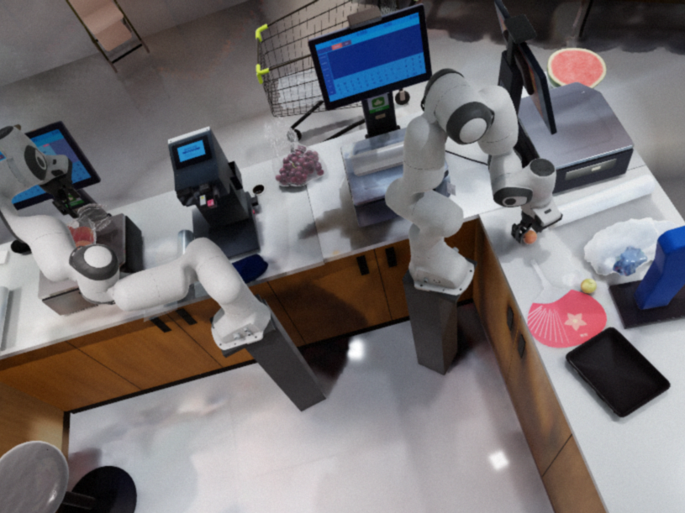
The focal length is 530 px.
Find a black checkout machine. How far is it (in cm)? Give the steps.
Location: (400, 41)
Edge pixels: (320, 86), (430, 56)
Apparent span = √((430 - 320)² + (86 - 56)²) = 114 px
Physical span ≈ 38.3 cm
Depth = focal length · physical span / apparent span = 530 · 38.3 / 114 = 178.1 cm
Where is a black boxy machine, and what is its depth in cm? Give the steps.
Location: (209, 180)
Edge pixels: (188, 132), (242, 255)
Apparent span = √((242 - 188)² + (255 - 132)²) = 134 px
Physical span ≈ 47.8 cm
Depth = focal length · physical span / apparent span = 530 · 47.8 / 134 = 189.1 cm
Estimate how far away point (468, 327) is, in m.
2.595
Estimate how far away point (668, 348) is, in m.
1.567
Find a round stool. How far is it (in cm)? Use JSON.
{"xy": [62, 472], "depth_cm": 210.1}
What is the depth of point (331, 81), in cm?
179.5
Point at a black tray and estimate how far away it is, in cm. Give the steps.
Location: (603, 363)
Edge pixels: (595, 392), (639, 351)
Apparent span = √((639 - 595)² + (392 - 351)²) = 60 px
Physical span ≈ 18.4 cm
Depth = focal length · physical span / apparent span = 530 · 18.4 / 60 = 162.5 cm
